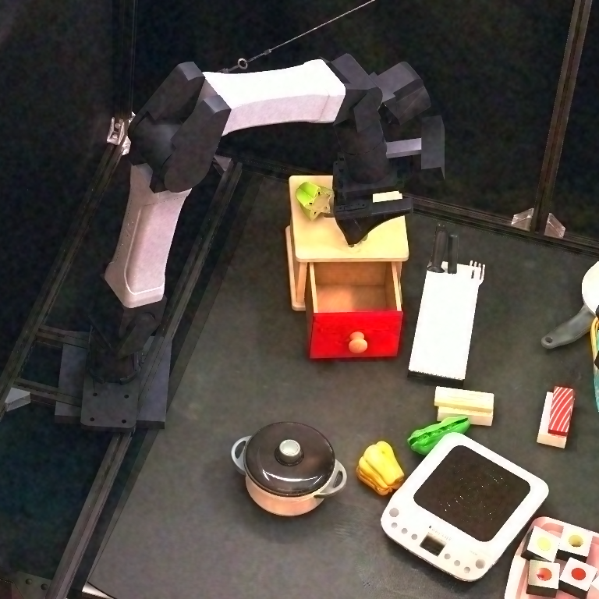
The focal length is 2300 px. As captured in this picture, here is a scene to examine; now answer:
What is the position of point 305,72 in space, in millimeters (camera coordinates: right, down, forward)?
(7, -272, 2751)

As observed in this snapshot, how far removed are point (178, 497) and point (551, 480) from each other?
0.474 m

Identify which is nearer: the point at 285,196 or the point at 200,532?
the point at 200,532

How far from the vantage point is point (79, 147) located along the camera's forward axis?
3.035 metres

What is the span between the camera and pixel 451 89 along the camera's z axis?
304.4cm

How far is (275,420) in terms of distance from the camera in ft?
9.685

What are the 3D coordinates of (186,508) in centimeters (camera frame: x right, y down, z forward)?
(-14.0, 26.0, 285.3)

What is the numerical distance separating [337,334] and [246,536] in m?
0.307

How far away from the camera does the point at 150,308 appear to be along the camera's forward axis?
9.343 ft

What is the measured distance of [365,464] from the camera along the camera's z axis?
2.868 meters

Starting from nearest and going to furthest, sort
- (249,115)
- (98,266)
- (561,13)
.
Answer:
1. (249,115)
2. (561,13)
3. (98,266)

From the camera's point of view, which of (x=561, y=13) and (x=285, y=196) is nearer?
(x=561, y=13)

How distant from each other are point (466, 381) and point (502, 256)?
0.754 ft

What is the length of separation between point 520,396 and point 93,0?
29.69 inches

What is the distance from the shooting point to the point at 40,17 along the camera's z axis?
276.5 centimetres

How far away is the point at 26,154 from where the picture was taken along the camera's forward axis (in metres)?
2.905

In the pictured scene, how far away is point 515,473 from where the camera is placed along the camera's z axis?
287.8cm
